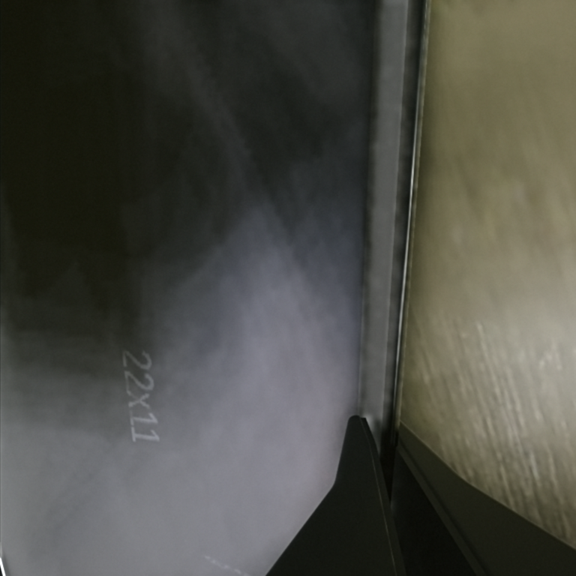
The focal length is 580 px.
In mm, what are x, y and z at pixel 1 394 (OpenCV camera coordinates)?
(-67, 25, 137)

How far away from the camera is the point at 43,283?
0.122 m

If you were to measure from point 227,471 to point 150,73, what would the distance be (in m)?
0.082

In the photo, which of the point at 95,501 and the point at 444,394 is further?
the point at 95,501

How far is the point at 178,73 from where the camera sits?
9.9 centimetres

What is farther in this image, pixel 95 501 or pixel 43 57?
pixel 95 501

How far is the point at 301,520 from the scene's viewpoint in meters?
0.128

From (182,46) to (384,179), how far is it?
0.041 m

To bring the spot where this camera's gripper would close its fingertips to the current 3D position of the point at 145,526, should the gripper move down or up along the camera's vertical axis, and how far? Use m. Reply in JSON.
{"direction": "down", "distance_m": 0.028}

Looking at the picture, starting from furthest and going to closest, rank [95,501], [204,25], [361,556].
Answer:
[95,501]
[204,25]
[361,556]

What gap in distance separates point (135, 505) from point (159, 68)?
98 mm

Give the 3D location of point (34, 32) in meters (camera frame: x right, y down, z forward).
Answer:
(-0.044, -0.045, 0.103)

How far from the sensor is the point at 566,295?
9.7 centimetres

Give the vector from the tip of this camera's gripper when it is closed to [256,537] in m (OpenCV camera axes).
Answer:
(-0.023, 0.027, 0.024)

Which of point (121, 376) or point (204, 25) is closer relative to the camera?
point (204, 25)

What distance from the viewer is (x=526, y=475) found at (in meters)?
0.111

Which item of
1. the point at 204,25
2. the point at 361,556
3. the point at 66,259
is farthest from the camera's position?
the point at 66,259

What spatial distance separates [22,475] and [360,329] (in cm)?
9.6

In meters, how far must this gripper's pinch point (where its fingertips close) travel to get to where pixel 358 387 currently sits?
0.011

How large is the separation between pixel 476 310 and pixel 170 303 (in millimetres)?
58

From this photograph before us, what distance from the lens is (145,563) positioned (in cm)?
14.5

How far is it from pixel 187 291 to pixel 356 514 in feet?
0.191

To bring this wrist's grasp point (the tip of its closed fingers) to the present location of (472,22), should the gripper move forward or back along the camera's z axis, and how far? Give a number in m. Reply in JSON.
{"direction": "back", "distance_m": 0.023}

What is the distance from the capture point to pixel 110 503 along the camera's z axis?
141 millimetres

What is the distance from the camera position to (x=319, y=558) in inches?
2.42

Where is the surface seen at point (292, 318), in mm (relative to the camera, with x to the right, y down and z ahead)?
(1, 6, 110)

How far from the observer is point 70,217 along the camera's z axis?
0.115 metres
